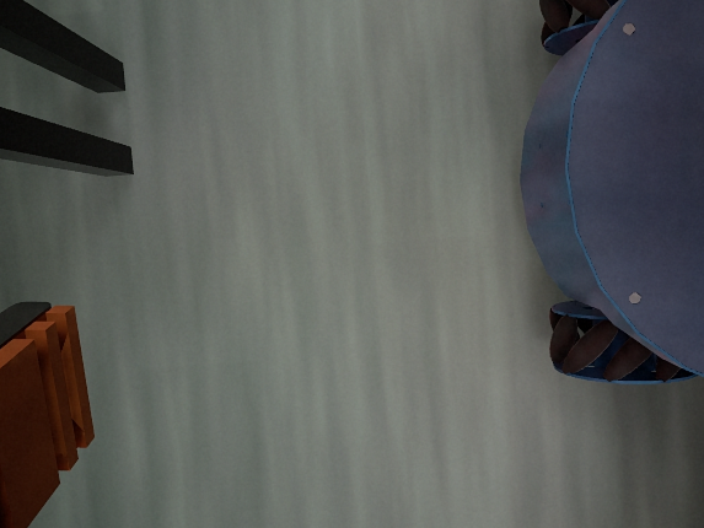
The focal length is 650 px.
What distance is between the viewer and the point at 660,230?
0.675 metres

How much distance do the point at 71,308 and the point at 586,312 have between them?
810 millimetres

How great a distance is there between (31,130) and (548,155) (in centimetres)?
55.8

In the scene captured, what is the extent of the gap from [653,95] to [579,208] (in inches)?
5.51

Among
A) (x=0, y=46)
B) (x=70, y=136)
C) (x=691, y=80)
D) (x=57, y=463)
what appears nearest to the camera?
(x=57, y=463)

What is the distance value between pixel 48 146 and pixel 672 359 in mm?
707

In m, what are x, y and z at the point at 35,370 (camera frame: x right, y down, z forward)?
(-0.029, 0.010, 0.062)

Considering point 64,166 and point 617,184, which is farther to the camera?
point 64,166

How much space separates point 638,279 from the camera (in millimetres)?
679

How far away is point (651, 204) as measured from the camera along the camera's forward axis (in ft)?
2.209

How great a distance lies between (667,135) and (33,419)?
2.364 feet

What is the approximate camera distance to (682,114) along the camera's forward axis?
666 millimetres

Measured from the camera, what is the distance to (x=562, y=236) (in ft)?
2.410

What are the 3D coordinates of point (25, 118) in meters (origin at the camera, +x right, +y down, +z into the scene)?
(-0.329, -0.147, 0.675)

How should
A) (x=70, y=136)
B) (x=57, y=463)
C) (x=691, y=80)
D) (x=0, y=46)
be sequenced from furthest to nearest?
(x=70, y=136) > (x=0, y=46) > (x=691, y=80) > (x=57, y=463)

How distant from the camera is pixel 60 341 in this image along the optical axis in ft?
0.225

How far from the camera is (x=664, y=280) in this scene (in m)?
0.678

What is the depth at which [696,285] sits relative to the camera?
26.66 inches

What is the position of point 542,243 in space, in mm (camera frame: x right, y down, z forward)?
(249, -27, 843)

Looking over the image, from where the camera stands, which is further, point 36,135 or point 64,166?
point 64,166

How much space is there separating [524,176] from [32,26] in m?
0.603

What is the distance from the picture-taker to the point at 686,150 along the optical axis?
2.193 feet

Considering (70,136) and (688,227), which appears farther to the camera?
(70,136)
